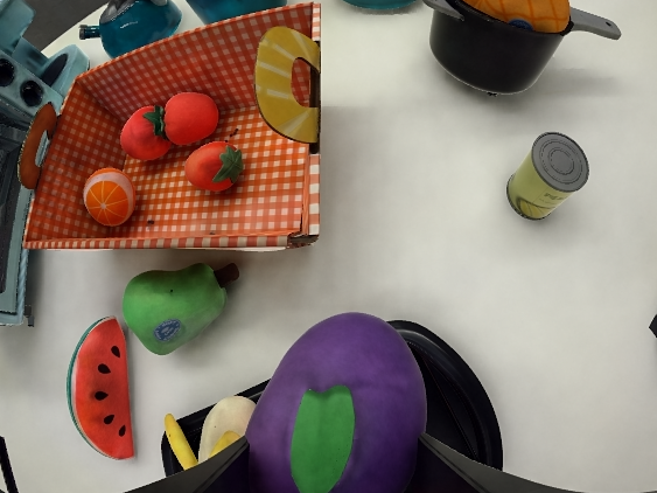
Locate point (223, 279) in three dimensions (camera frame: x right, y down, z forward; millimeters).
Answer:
(-81, 25, 254)

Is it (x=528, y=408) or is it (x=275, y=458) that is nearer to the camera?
(x=275, y=458)

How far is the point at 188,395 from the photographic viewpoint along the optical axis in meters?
0.258

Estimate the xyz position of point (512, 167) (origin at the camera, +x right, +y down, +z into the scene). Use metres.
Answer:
(0.151, -0.065, 0.248)

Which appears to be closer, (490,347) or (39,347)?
(490,347)

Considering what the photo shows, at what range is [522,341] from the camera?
0.218 metres

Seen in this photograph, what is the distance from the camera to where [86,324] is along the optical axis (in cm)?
29.7

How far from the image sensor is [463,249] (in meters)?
0.242

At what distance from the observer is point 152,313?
0.218 meters

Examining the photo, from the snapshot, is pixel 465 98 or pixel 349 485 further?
pixel 465 98

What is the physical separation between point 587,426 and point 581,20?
1.099 ft

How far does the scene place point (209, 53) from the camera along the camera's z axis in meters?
0.241

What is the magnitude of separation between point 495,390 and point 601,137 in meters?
0.246

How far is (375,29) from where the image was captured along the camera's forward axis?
0.308 m

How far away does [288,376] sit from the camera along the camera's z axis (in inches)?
3.75

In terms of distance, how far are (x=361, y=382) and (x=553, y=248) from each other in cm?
21.8

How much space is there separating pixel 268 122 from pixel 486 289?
0.187 m
